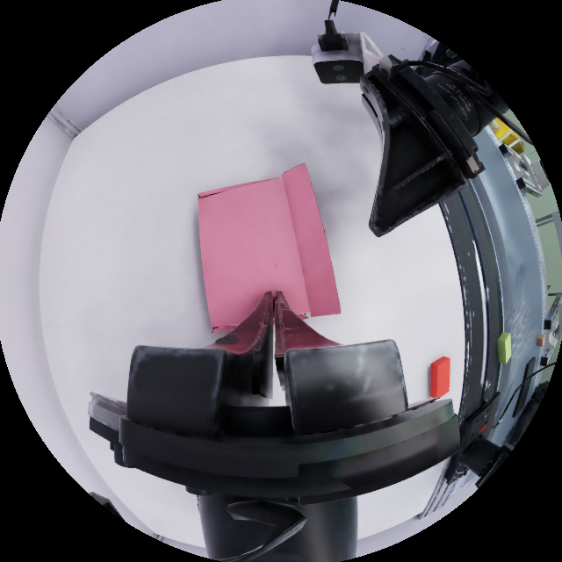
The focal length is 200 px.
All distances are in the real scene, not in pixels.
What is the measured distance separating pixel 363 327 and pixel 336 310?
6.6 centimetres

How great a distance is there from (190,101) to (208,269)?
12.10 inches

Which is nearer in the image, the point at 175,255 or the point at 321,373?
the point at 321,373

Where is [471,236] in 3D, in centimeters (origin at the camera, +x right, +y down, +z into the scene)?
(28.2, -6.6, 19.1)

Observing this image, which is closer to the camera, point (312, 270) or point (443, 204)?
point (312, 270)

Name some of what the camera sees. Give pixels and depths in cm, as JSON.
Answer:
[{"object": "red block", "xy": [438, 386], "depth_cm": 15.9}]

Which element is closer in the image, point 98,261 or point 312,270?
point 312,270

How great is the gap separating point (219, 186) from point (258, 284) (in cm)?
12.2

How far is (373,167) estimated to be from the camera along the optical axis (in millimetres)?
197

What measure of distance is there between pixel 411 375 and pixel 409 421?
0.724ft

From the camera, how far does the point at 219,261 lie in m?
0.155

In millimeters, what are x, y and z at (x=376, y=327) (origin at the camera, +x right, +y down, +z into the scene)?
(96, 46, 179)

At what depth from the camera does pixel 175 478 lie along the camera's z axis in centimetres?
1.6

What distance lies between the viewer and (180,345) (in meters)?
0.174

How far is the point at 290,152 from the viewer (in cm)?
19.6

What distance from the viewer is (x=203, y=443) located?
1.9 centimetres

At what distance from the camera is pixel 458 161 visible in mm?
74

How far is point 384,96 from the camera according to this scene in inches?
3.20
